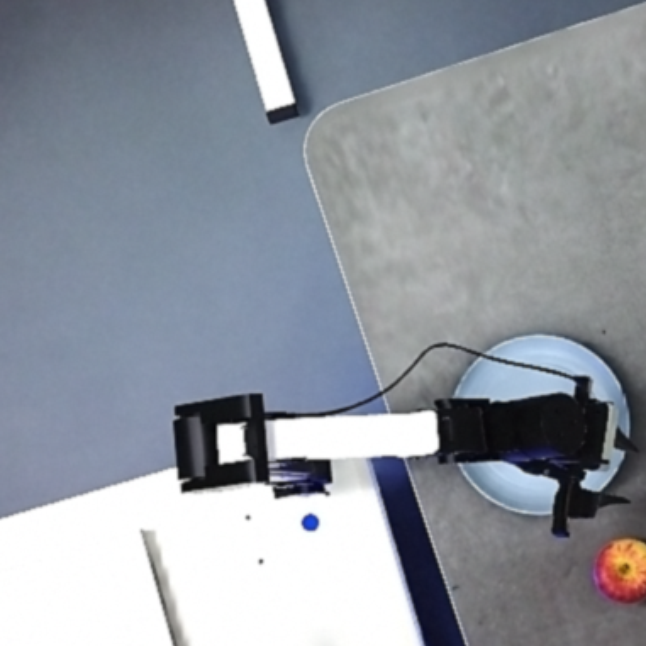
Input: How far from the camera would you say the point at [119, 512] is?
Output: 3.23 meters
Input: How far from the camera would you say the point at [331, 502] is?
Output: 3.23 meters
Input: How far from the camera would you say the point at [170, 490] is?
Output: 3.23 meters
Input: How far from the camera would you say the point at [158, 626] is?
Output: 3.19 meters
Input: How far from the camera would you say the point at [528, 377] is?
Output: 3.22 meters
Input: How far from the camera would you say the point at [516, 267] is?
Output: 3.24 meters
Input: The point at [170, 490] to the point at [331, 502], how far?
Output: 0.18 meters
